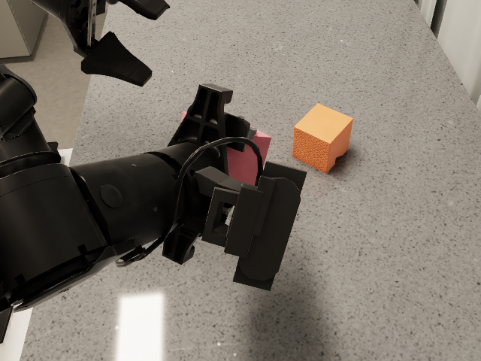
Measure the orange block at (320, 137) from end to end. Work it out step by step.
Physical size ≈ 8.5 cm
Edge pixels: (307, 164), (334, 110)
Apparent size = sqrt((334 - 307)^2 + (164 - 110)^2) = 60 px
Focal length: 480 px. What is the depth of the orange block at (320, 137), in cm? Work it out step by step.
Depth = focal length * physical size / apparent size = 480 * 8.5 / 60 = 68.0 cm
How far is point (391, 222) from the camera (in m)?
0.623
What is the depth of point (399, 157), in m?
0.699
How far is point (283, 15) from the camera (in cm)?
97.1
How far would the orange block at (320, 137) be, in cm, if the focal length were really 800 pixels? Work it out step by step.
Depth = focal length * physical size / apparent size = 800 * 8.5 / 60 = 113.3 cm
